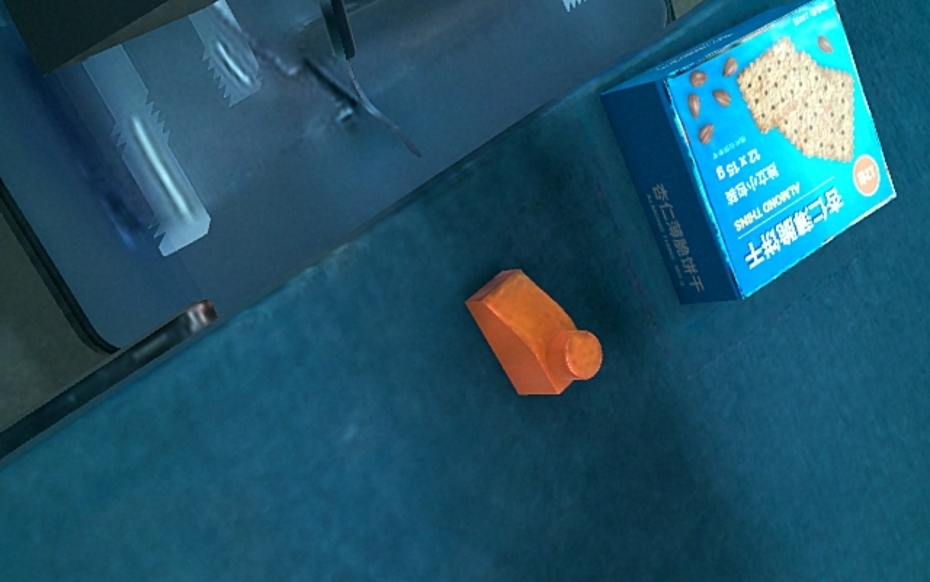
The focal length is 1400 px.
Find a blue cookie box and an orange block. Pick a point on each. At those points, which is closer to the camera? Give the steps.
Blue cookie box: pixel (794, 175), depth ≈ 83.9 cm
Orange block: pixel (523, 336), depth ≈ 74.2 cm
Comparison: 74.2 < 83.9
Closer: orange block
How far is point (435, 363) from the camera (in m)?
0.75
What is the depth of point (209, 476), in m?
0.67
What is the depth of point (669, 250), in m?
0.84
